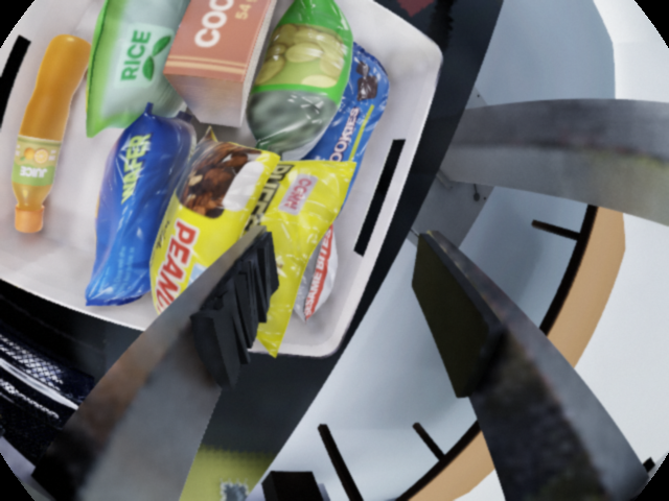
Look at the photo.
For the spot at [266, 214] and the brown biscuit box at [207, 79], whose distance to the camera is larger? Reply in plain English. Of the spot at [266, 214] and the brown biscuit box at [207, 79], the more distant from the viewpoint is the spot at [266, 214].
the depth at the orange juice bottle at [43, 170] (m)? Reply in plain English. Measured from the camera, the orange juice bottle at [43, 170] is 0.115 metres away.
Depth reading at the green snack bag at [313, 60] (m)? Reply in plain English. Looking through the camera, the green snack bag at [313, 60] is about 0.126 metres away.
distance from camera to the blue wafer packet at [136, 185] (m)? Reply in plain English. The blue wafer packet at [136, 185] lies at roughly 0.103 metres from the camera.
